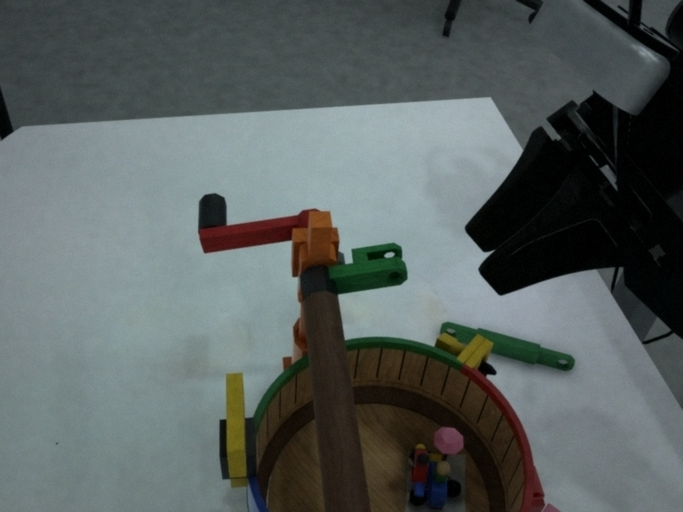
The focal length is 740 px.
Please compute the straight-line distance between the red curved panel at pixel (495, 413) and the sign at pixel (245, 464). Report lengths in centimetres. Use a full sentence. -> The segment joining the red curved panel at pixel (495, 413) and the sign at pixel (245, 464) has a length of 19.8 centimeters.
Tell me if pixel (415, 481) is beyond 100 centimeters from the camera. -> no
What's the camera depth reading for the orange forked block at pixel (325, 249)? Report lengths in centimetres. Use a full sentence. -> From the viewpoint of this photo, the orange forked block at pixel (325, 249) is 49.6 centimeters away.
